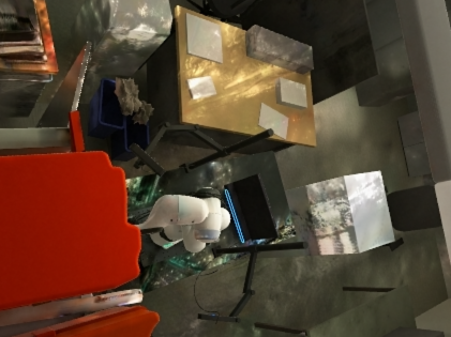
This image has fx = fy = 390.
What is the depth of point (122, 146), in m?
2.92
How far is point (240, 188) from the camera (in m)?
2.33
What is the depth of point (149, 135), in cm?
310.2
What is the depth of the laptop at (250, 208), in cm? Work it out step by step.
Actual size ≈ 37.6 cm
Opposite edges: (241, 179), (261, 239)
Apparent size = sqrt((261 - 241)^2 + (239 - 179)^2) = 63 px
Depth = focal length * actual size / apparent size = 390 * 37.6 / 63 = 232.8 cm
